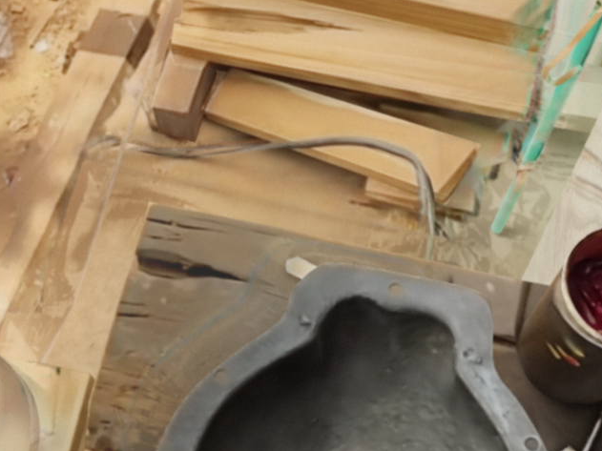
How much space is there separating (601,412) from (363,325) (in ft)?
0.896

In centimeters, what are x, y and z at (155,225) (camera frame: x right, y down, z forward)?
(-15.7, 0.0, 104.9)

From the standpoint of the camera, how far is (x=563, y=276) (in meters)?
0.803

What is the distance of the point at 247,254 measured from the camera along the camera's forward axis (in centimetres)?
103.2

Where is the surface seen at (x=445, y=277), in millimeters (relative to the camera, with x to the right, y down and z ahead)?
(149, 54, 1013)

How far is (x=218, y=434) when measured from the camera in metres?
0.797

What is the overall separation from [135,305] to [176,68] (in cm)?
101.8

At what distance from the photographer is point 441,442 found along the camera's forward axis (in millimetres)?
831

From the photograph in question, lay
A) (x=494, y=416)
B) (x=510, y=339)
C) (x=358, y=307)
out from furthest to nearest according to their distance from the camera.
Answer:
(x=510, y=339) > (x=358, y=307) > (x=494, y=416)

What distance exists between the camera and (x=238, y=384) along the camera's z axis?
2.614ft

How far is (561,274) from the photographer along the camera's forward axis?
2.649ft

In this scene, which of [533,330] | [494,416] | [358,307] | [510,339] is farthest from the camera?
[510,339]

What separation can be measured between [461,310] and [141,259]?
374 mm

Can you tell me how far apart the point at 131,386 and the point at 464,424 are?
0.349 metres

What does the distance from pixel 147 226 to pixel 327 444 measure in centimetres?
32.9

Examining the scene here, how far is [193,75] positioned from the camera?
6.354 feet

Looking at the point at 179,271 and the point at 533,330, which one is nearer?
the point at 533,330

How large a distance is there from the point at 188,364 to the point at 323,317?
0.727 feet

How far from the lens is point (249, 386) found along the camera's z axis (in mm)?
804

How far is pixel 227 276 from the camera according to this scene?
1.022 meters

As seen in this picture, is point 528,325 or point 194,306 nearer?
point 528,325

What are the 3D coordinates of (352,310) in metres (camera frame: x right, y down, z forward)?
(0.044, 0.072, 0.830)
